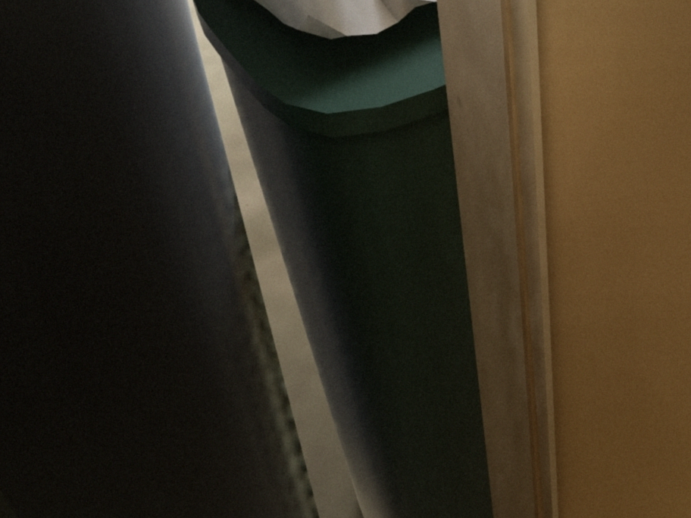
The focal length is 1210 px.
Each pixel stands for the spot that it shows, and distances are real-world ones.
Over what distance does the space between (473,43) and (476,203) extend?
14.3cm

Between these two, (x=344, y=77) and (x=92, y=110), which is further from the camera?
(x=344, y=77)

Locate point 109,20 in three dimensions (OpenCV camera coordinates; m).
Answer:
(-0.120, -0.121, 0.616)

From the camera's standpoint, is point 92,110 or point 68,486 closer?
point 92,110

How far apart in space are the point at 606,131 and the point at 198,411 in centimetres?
32.8

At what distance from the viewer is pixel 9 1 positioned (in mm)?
572

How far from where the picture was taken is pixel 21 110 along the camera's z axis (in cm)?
61.0

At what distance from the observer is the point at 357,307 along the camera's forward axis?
96.0 centimetres

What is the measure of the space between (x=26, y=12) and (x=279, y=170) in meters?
0.366

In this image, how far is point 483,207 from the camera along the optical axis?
793 millimetres

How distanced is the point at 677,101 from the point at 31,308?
0.392 metres

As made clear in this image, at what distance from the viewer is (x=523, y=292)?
76.0 cm

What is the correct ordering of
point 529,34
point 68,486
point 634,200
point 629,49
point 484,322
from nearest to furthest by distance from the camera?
point 529,34 → point 629,49 → point 634,200 → point 68,486 → point 484,322

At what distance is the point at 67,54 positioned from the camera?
0.607 metres

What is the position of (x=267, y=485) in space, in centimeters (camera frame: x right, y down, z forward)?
(-6.0, 17.3, 92.5)

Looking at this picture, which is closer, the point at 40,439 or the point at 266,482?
the point at 40,439

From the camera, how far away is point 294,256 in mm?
1034

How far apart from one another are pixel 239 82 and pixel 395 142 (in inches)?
6.14

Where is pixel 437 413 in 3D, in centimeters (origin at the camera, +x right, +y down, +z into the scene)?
(8.0, 13.4, 104.9)

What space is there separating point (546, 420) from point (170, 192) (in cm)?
31.7

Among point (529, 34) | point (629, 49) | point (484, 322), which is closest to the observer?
point (529, 34)

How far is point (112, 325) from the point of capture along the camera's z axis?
28.62 inches

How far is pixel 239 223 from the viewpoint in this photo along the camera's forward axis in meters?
0.822
